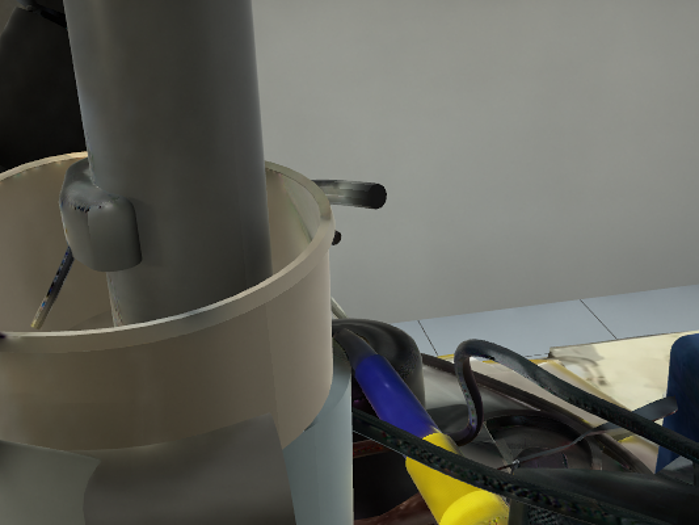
1. How far is the black cables @ column 548, row 406 from me, looking through this camera?
46 centimetres
2. Depth of the spot at pixel column 502, row 76 from the viewer?
202 centimetres
3. In terms of distance from the camera, does the spot at pixel column 16, row 75 exceed the spot at pixel column 476, row 276? Return a boolean.
false
4. how far apart the black cables @ column 548, row 406 and the spot at pixel column 502, row 76
164 centimetres
5. The spot at pixel column 268, row 129 — depth?
197 centimetres
6. I want to know how far the spot at pixel column 16, row 75 is from the spot at pixel column 476, row 276.
191 centimetres
7. How far is the spot at pixel column 359, row 377 away from the spot at pixel column 282, row 15?
161 centimetres
